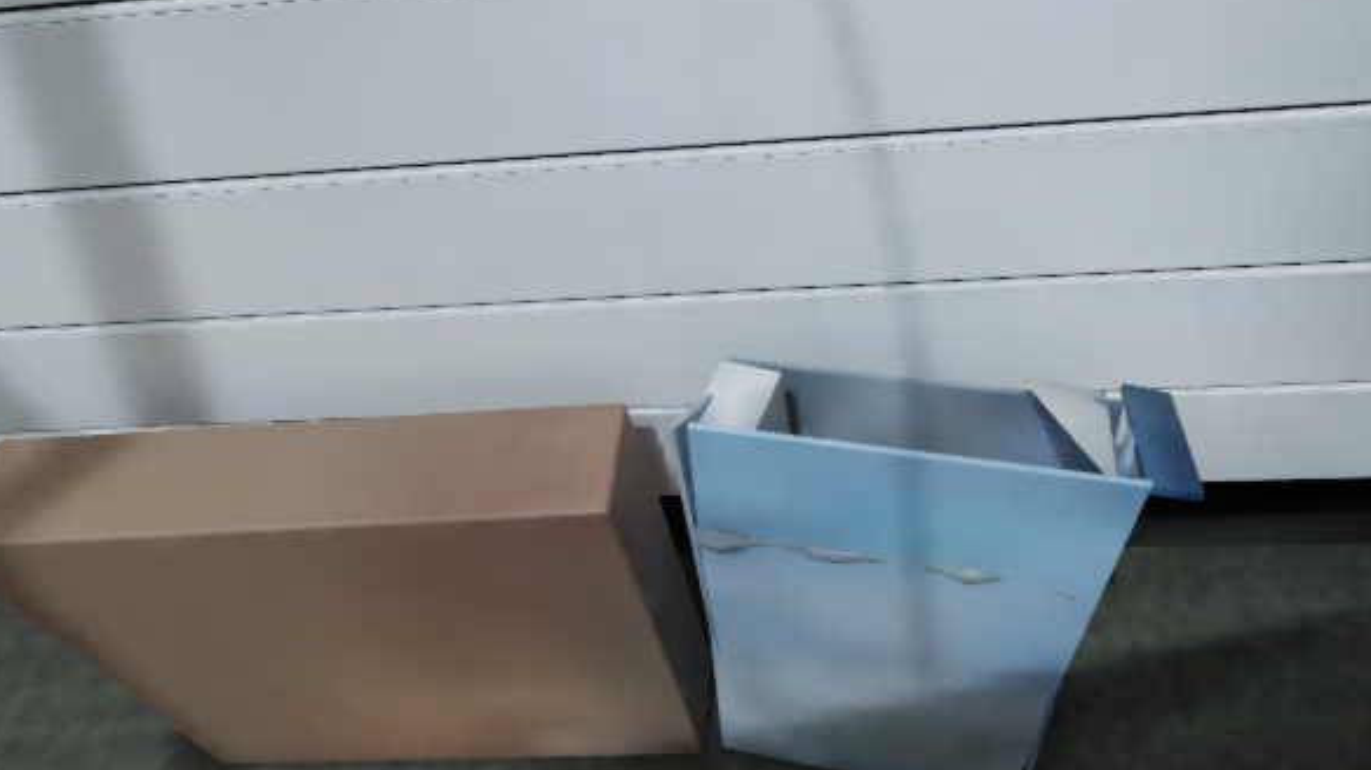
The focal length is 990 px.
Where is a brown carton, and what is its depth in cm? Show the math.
Pixel: (571, 644)
Opposite edges: (0, 598), (684, 577)
Span in the image = √((684 − 0)² + (598 − 577)²) = 684 px
Actual span ≈ 34.5 cm
Depth = focal length × actual span ÷ span in the image = 990 × 34.5 ÷ 684 = 49.9 cm
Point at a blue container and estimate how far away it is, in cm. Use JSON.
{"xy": [944, 503], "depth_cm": 38.1}
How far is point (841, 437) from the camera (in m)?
0.465
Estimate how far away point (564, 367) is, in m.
0.498
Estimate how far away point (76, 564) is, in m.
0.481
